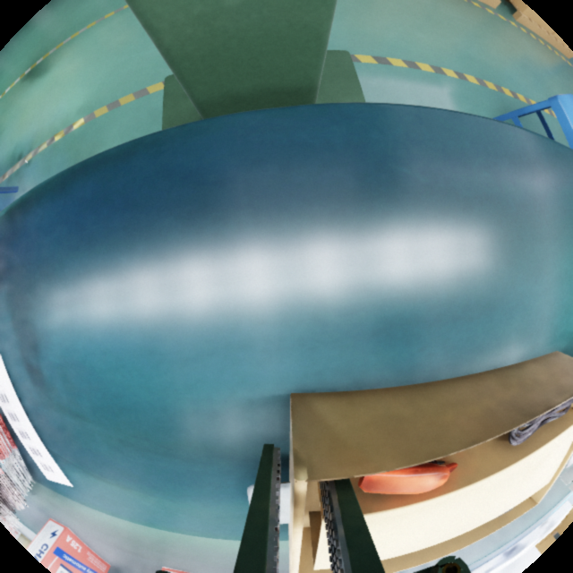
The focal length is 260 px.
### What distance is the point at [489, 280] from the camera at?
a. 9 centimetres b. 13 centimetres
b. 13 centimetres

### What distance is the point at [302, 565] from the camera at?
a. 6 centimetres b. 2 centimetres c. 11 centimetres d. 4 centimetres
c. 11 centimetres

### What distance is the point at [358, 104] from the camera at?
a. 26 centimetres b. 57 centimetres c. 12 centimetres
c. 12 centimetres

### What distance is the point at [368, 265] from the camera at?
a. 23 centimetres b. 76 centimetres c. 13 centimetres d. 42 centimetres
c. 13 centimetres

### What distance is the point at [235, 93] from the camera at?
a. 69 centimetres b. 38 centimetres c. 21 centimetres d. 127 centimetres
c. 21 centimetres

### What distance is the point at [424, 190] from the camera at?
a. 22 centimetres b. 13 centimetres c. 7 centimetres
b. 13 centimetres

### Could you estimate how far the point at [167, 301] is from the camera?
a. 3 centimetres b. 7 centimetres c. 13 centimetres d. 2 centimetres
c. 13 centimetres

